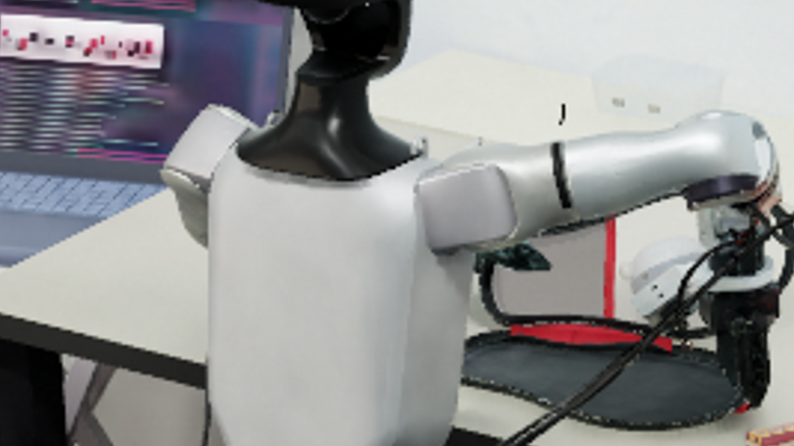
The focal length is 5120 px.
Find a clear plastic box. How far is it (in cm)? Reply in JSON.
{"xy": [673, 90], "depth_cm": 506.5}
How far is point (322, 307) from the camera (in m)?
4.120
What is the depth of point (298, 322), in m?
4.136
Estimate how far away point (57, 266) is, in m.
4.783
